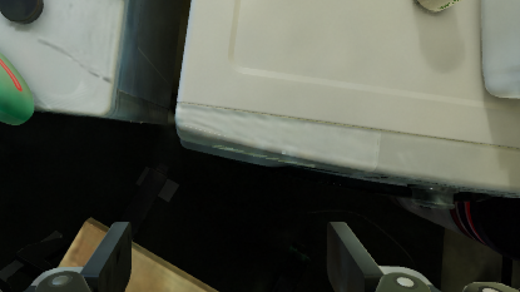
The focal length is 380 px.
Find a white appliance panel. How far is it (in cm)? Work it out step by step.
Location: (326, 148)
Opposite edges: (175, 126), (378, 154)
Size in pixels = sqrt((378 - 175)**2 + (154 - 126)**2) = 205 px
Real size ~ 22.1 cm
Depth = focal length * real size / size in pixels = 380 * 22.1 / 205 = 41.0 cm
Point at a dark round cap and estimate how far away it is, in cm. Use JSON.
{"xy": [16, 6], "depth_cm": 47.6}
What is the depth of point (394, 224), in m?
1.445
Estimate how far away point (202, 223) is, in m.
1.407
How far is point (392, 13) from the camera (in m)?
0.430
